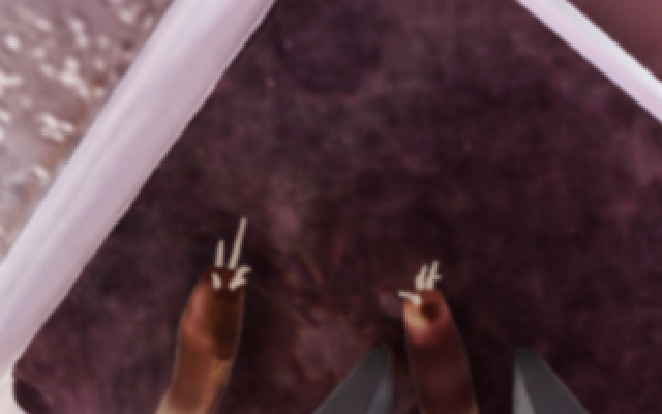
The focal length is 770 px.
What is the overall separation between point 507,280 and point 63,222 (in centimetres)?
6.6

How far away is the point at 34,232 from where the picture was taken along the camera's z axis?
85 millimetres

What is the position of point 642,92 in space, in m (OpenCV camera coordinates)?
(0.029, -0.011, 0.068)

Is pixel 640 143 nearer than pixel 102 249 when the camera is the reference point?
Yes

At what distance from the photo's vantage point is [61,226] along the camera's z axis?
0.09 m

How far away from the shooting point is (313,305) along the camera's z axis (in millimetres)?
129

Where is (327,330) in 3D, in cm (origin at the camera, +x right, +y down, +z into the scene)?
(0.0, 2.0, 12.9)

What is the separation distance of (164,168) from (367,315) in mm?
39

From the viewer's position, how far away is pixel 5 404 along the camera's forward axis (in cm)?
15.0

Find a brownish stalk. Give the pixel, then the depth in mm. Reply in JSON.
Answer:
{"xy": [435, 375], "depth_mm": 120}

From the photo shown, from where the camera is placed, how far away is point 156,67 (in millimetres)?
75

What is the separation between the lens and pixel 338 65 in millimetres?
111

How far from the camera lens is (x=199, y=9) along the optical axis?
7.1 centimetres

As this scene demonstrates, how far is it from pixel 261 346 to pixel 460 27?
6.4 cm

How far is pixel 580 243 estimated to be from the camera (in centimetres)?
11.6

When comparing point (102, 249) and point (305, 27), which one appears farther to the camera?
point (102, 249)

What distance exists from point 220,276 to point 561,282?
5.2 centimetres
